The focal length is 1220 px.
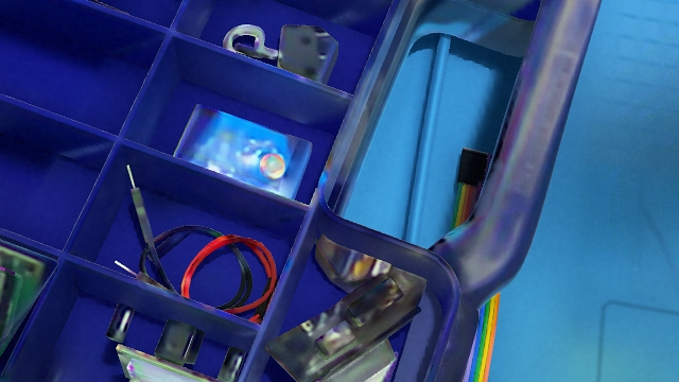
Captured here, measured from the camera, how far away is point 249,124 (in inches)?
12.87

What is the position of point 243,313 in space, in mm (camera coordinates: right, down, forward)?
(-25, 31, 313)

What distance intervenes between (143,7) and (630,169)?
0.521ft

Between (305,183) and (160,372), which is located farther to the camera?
(305,183)

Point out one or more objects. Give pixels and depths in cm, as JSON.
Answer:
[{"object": "coiled wires", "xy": [142, 218], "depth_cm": 31.0}, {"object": "grey electronic component", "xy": [316, 64], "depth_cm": 33.2}]

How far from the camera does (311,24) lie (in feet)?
1.132

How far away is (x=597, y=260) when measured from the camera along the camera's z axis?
0.372 metres

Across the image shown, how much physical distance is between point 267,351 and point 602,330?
0.118 m

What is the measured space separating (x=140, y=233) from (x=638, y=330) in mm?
152

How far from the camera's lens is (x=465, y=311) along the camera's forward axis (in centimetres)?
31.2

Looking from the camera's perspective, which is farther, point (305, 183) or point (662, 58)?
point (662, 58)

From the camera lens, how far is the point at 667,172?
0.385 metres

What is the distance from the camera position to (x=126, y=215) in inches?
12.63

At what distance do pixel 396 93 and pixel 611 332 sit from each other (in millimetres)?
100

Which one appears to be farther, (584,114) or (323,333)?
(584,114)

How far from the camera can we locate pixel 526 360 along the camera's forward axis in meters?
0.359

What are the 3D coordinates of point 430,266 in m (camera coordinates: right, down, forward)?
(0.022, 0.019, 0.301)

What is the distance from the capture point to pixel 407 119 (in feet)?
1.268
